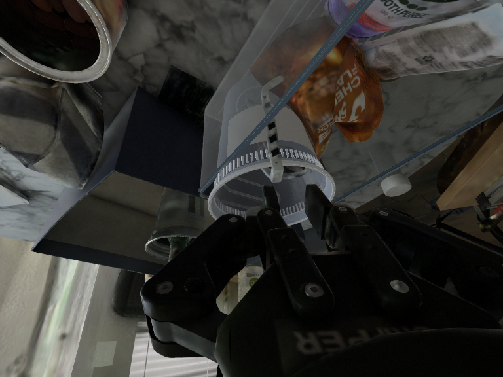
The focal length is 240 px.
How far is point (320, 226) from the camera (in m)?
0.141
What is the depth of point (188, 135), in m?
0.303
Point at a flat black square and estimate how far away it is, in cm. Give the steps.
Pixel: (190, 101)
Endpoints: (163, 84), (206, 106)
Span in pixels = √((206 - 163)² + (106 - 84)²) = 48 px
Real span ≈ 5.4 cm
Distance = focal length × real span / span in pixels = 240 × 5.4 / 48 = 27.0 cm
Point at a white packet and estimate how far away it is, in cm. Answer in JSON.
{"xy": [473, 32], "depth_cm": 14.6}
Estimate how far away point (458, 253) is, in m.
0.091
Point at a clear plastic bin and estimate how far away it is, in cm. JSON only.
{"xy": [245, 112], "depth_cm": 20.3}
